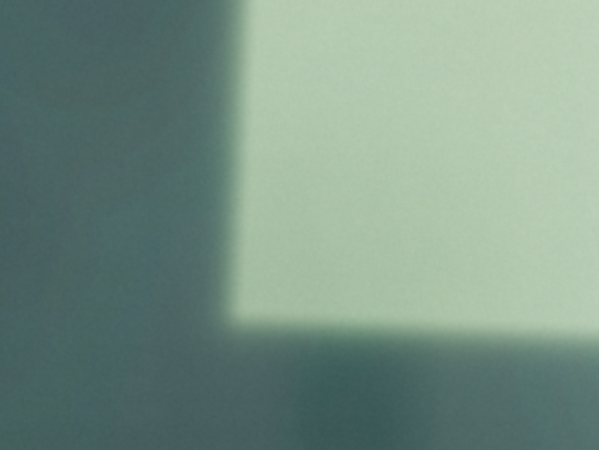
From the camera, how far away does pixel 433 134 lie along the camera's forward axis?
8.8 cm

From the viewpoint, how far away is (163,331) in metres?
0.089

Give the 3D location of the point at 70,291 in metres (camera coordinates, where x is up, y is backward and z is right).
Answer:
(-0.004, -0.090, -0.015)

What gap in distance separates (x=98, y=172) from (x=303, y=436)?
0.022 m

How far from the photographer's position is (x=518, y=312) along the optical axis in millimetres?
88

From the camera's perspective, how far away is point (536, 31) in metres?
0.087

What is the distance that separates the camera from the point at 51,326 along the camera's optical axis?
0.295ft

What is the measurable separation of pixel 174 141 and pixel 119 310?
12 mm

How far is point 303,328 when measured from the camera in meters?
0.089

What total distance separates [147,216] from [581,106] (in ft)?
0.099

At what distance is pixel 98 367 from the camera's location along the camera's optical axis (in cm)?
9.0

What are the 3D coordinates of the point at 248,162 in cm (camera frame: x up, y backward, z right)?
(0.4, -8.9, -0.3)

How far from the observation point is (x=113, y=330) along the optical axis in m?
0.090

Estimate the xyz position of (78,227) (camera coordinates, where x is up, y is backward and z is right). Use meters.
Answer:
(0.000, -0.090, -0.015)

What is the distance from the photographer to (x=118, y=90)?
8.9cm

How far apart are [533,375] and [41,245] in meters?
0.034
